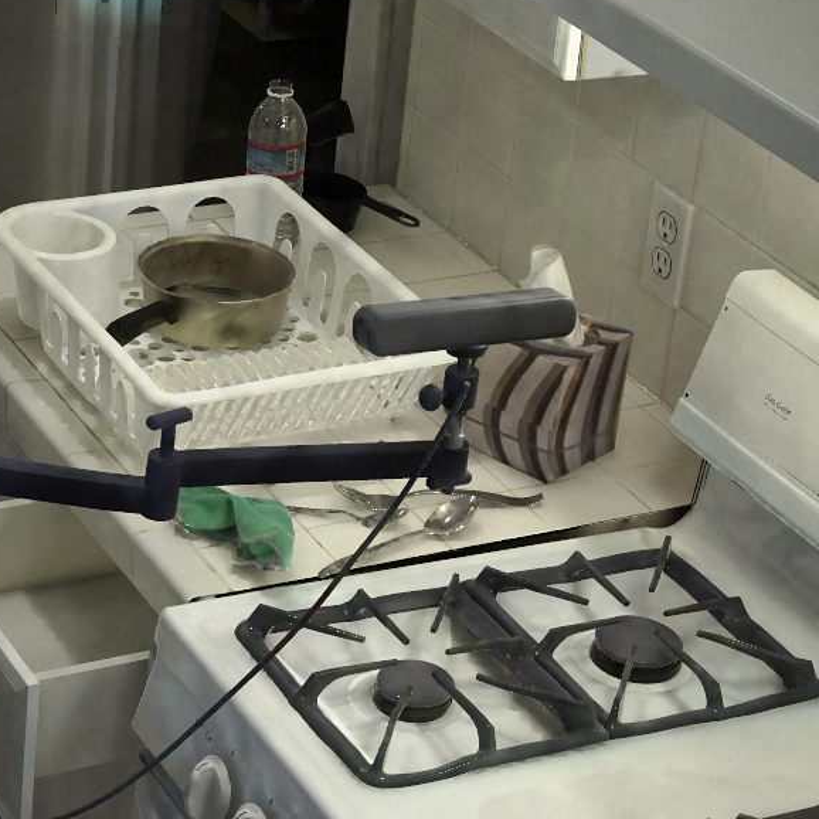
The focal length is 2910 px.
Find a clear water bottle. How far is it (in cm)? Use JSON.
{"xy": [288, 149], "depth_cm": 315.5}
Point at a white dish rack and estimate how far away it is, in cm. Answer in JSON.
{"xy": [78, 260], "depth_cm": 291.6}
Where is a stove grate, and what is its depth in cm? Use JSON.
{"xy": [461, 605], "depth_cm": 259.2}
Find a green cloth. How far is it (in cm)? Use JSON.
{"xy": [265, 519], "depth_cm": 260.7}
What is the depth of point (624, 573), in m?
2.698
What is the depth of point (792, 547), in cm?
265.7
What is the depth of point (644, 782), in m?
2.378
